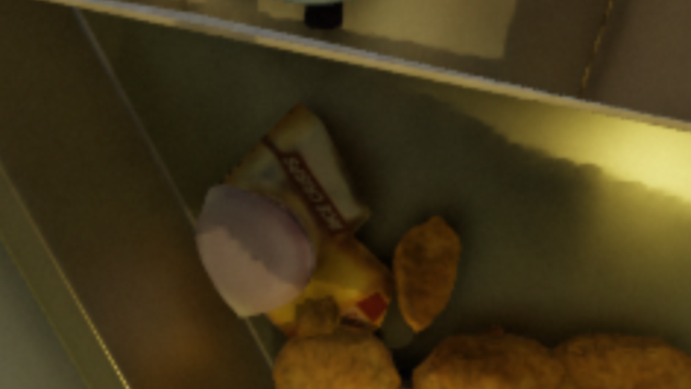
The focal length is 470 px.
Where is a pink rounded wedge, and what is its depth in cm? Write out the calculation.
Location: (279, 267)
Opposite edges: (223, 184), (283, 305)
Apparent size = sqrt((283 - 223)^2 + (305 - 184)^2) = 135 px
Physical size ≈ 7.2 cm
Depth = focal length * physical size / apparent size = 470 * 7.2 / 135 = 25.1 cm
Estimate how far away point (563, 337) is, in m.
0.272
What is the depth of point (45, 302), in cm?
21.7
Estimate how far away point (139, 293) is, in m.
0.245
